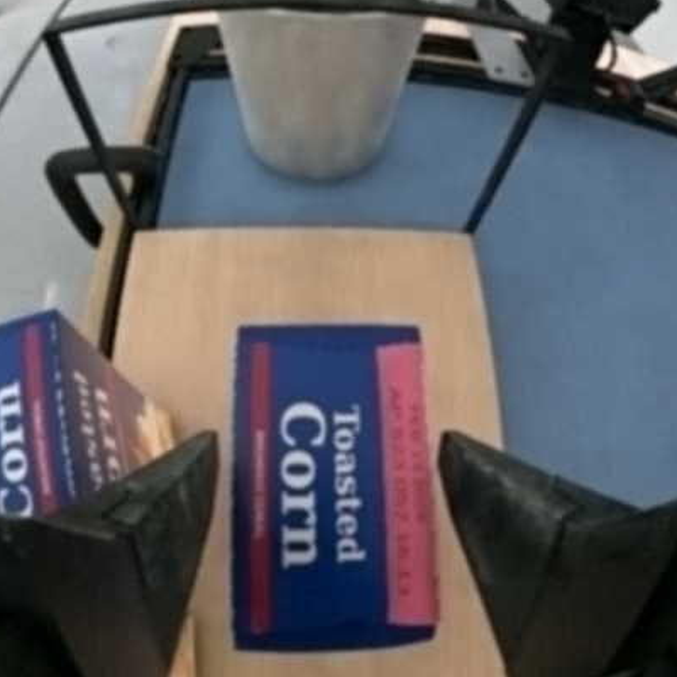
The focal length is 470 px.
Q1. How much distance separates the camera from the spot at pixel (549, 535)? Give it in m. Just the number.
A1. 0.065

Q2. How much distance separates the camera from the blue cereal box at pixel (297, 518)? Give it in m. Just the number.
A2. 0.092

Q3. How much distance separates the camera from the spot at pixel (510, 410)? Give it in m. Just the number.
A3. 0.278

Q4. How much distance separates the camera from the spot at pixel (263, 474)? Give it in m. Just the number.
A4. 0.095

Q5. How much distance separates the camera from the spot at pixel (205, 420)? Give it in m. Just the number.
A5. 0.216

Q6. How much distance separates the camera from the spot at pixel (484, 22)? Give it in m. Just the number.
A6. 0.143

Q7. depth from camera for the spot at pixel (115, 425)
Give it in m. Just the number.
A7. 0.132

Q8. Under 0.67 m from the camera, the spot at pixel (672, 471)? Answer yes or no.
A8. Yes.

